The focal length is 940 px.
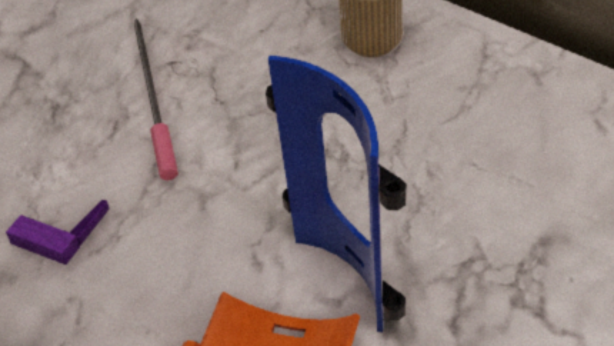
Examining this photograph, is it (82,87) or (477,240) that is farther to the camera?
(82,87)

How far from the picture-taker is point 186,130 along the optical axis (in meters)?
0.761

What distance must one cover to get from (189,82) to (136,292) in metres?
0.202

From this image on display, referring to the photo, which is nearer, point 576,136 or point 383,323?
point 383,323

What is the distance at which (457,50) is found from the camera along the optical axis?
79.5cm

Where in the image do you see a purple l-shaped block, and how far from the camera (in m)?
[60,250], 0.679 m

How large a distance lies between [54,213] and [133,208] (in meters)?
0.059

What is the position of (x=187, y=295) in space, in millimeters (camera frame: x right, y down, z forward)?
(-83, 85, 667)

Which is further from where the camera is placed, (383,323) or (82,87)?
(82,87)

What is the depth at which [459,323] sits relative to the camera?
636 millimetres

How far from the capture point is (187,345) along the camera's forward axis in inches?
24.56

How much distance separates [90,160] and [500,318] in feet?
1.112

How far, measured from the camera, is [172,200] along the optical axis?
719 mm

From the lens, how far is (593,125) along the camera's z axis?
73.3 cm

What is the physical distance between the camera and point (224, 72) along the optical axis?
79.9cm

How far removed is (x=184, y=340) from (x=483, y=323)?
0.201m

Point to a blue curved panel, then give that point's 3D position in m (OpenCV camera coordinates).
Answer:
[307,200], at (0.001, 0.019, 0.640)

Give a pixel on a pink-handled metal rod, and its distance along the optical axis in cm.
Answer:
[160, 136], 74.0 cm

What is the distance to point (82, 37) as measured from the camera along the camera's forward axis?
838mm

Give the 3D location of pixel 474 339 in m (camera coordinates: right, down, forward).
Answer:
(0.112, 0.111, 0.627)
